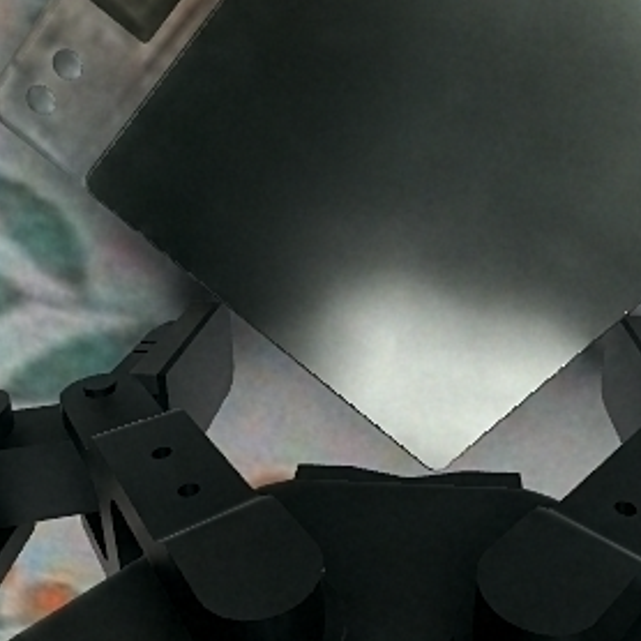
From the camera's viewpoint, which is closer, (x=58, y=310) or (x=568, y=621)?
(x=568, y=621)

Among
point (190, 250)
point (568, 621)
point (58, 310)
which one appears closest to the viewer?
point (568, 621)

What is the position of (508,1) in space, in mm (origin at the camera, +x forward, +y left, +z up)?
(109, -33, 56)

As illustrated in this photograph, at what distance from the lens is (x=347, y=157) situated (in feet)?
0.410

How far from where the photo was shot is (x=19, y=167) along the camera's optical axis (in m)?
0.155

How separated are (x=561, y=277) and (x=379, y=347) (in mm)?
40

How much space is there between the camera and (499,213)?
4.88 inches

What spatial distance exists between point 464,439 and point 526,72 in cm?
7.8

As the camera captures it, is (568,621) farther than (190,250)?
No

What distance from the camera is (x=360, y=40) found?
0.381ft

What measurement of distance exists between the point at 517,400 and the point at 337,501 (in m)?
0.066

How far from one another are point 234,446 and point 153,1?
0.344 feet

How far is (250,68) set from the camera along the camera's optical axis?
0.398 feet

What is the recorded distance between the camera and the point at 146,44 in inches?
5.09

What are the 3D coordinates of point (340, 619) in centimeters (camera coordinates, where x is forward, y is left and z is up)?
(6.9, -0.2, -3.0)

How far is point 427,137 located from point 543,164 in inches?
0.88

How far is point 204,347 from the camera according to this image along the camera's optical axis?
0.454 ft

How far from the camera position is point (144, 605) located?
0.074 meters

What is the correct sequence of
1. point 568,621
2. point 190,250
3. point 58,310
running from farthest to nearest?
point 58,310 → point 190,250 → point 568,621

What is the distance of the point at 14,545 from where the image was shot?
114 millimetres

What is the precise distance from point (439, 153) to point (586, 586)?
0.273 ft

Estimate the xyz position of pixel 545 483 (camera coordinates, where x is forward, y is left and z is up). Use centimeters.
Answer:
(16.6, -5.8, -4.1)
